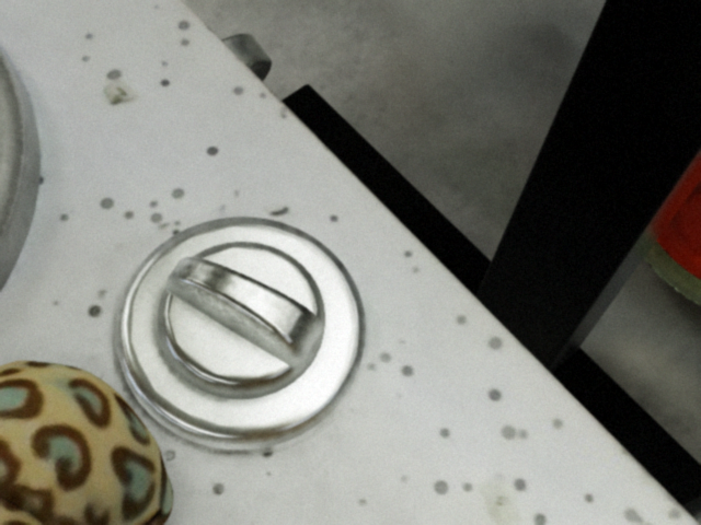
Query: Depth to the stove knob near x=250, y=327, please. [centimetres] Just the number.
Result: 20.5
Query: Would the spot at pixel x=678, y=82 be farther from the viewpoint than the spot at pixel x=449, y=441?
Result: yes
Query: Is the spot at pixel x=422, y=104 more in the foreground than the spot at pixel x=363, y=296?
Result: no
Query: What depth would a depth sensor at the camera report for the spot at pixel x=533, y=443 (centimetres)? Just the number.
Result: 21.6
